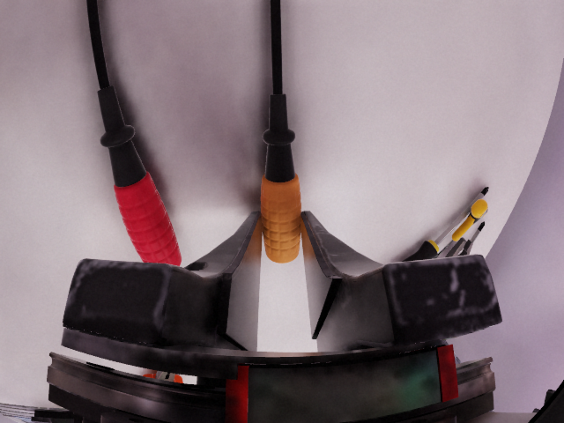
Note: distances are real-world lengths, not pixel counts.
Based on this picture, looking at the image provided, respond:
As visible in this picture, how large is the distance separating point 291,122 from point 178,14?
0.076 meters

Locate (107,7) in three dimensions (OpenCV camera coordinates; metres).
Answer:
(-0.070, -0.082, 0.069)

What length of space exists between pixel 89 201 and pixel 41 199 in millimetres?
30

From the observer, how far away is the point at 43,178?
0.097 metres

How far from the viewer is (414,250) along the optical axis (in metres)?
0.261

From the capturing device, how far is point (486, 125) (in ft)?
0.617

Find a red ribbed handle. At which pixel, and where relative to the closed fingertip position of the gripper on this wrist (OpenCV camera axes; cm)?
(157, 247), offset (-6.0, 1.9, -2.6)

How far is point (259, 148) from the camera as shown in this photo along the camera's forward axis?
0.440ft

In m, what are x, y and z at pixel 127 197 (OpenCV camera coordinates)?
(-0.067, -0.006, 0.103)

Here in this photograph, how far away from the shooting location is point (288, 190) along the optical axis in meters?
0.131

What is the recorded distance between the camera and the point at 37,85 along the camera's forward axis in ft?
0.240

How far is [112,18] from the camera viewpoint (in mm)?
73

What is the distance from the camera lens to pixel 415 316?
1.24 inches

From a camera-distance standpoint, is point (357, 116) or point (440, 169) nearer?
point (357, 116)

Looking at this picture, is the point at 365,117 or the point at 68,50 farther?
the point at 365,117

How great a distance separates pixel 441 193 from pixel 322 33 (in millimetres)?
184

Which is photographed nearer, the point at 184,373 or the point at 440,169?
the point at 184,373

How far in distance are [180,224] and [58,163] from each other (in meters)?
0.076
